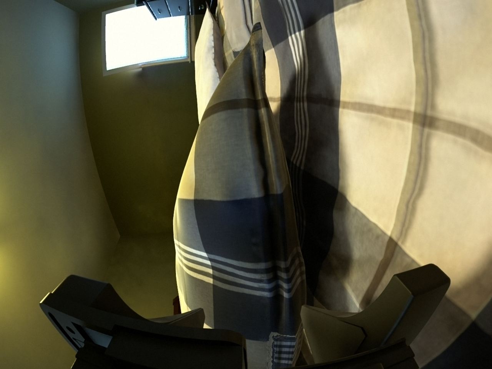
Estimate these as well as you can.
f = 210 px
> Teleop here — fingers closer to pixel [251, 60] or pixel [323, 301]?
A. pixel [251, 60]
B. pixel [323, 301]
B
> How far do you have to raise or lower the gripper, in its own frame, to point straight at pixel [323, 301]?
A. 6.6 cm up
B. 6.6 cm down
B
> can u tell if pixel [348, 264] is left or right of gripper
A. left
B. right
B
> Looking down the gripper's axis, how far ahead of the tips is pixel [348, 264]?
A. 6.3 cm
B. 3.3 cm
B
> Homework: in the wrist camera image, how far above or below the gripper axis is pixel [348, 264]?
1.6 cm up
